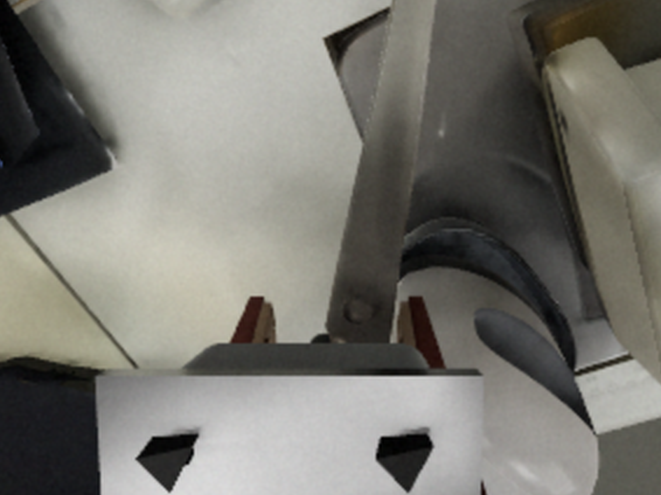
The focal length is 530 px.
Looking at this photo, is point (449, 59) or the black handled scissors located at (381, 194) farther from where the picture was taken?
Point (449, 59)
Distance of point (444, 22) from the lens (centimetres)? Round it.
22 centimetres
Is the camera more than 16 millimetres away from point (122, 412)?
Yes
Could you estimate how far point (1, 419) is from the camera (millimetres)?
309 millimetres
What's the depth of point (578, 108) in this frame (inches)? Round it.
6 inches
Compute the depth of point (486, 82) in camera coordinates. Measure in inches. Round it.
9 inches
